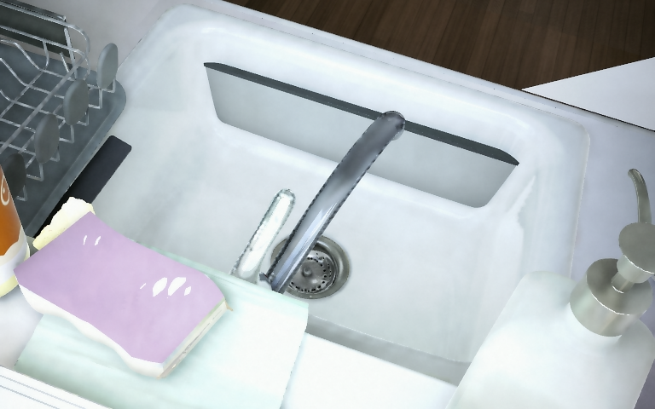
How far off is the faucet spout at column 358, row 158 from whoever took this picture? It's 713 mm away.
Okay, the tap handle at column 273, row 225 versus the sponge at column 160, row 327: which one's closer to the camera? Pretty sure it's the sponge.
Depth estimate for the spot at column 451, row 201, please. The depth is 1099 mm.
What's the depth of the spot at column 74, row 8 in this frame? Roughly 1036 mm.
please estimate depth for the spot at column 461, row 253 It's about 1066 mm away.
Estimate the camera's range to the spot at column 44, row 358. I'd estimate 431 mm.
